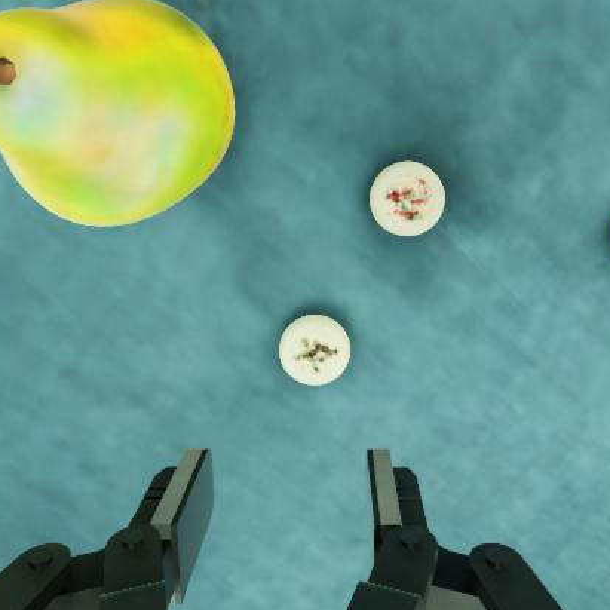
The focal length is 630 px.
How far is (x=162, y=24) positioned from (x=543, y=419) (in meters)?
0.20

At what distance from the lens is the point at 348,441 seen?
10.09 inches

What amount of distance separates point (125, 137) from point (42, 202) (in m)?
0.04

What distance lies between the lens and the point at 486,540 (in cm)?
26.6

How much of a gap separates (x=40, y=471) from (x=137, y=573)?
14.1cm

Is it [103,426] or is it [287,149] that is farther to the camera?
[103,426]

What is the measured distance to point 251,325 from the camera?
9.59 inches

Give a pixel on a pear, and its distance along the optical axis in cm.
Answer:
[138, 143], 17.0 cm

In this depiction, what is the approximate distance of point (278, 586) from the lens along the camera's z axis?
0.28m

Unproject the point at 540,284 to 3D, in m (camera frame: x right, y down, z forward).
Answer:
(0.089, -0.008, 0.232)

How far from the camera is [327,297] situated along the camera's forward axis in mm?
238

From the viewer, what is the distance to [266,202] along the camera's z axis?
22.9 cm

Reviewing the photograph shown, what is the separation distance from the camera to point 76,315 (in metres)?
0.25

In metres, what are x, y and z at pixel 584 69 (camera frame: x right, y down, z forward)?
(0.097, -0.082, 0.207)

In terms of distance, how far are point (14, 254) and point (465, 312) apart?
0.17 metres

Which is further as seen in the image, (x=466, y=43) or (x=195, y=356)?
(x=195, y=356)

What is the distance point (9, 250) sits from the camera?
23.9 centimetres
